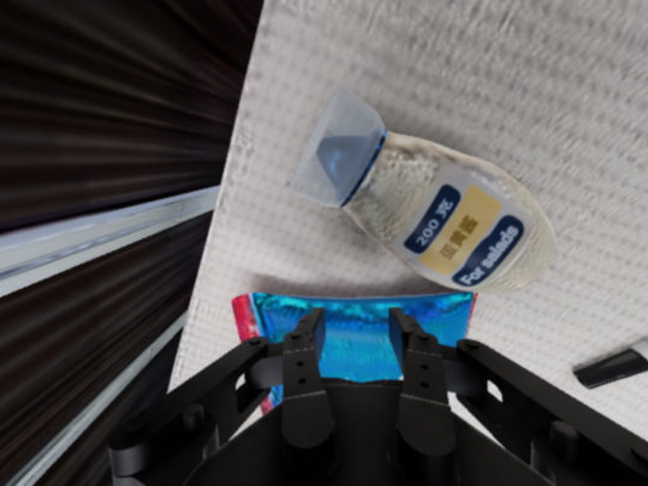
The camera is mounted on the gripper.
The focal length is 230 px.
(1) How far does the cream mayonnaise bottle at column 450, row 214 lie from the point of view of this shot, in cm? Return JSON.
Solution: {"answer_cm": 11.6}
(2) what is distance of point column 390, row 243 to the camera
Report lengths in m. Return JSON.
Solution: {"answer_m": 0.129}
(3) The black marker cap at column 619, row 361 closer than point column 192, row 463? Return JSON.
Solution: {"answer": false}
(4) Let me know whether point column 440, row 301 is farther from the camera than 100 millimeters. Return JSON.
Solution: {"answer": true}
